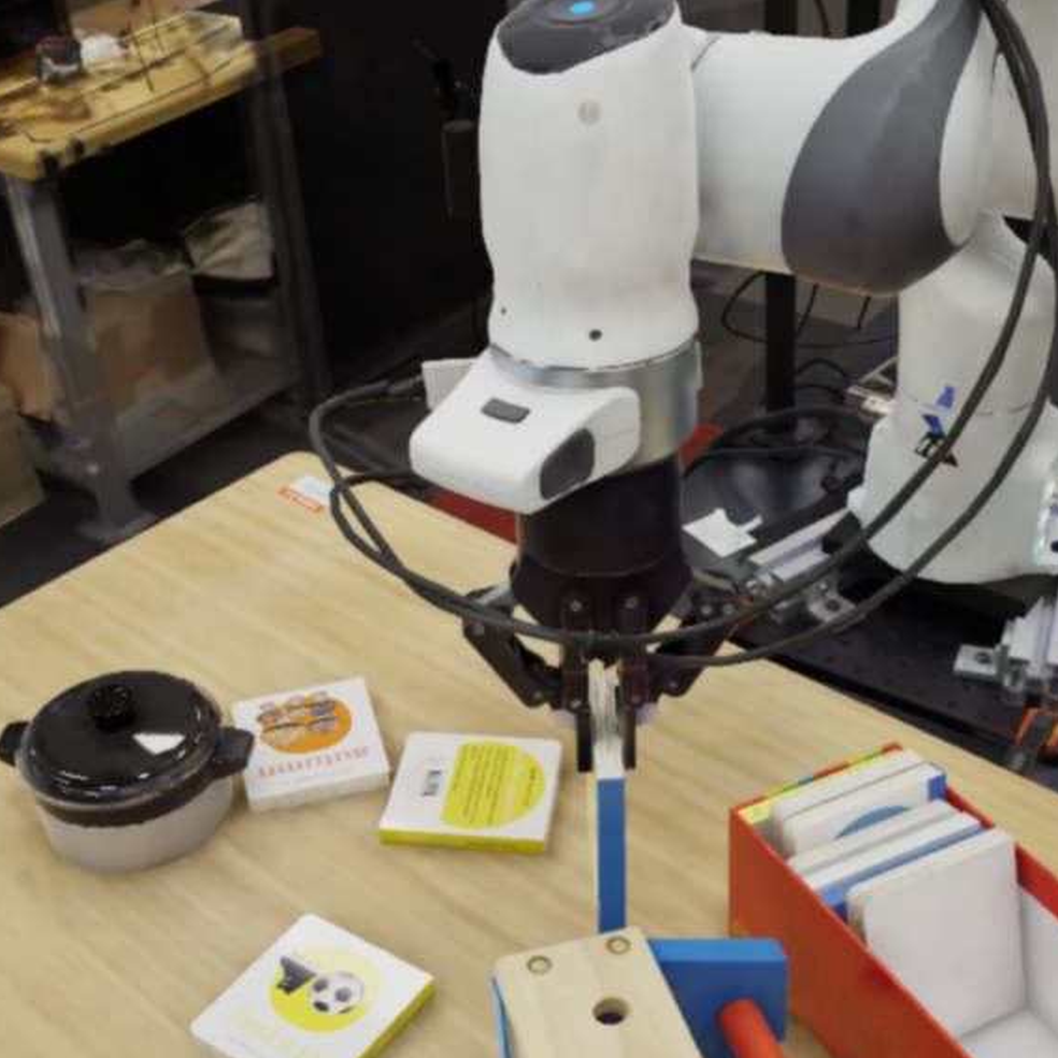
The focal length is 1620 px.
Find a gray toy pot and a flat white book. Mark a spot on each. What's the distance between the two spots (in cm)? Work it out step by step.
Gray toy pot: at (156, 834), depth ≈ 95.5 cm
Flat white book: at (460, 782), depth ≈ 99.2 cm
Gap in the image plane ≈ 18.3 cm
Depth gap = 99.2 - 95.5 = 3.7 cm
Distance = √(gap in the image plane² + depth gap²) = √(18.3² + 3.7²) = 18.7 cm
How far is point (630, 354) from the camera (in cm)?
64.3
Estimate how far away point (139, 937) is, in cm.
92.8
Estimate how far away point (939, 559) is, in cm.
124.1
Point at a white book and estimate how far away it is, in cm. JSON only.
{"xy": [610, 905], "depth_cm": 79.5}
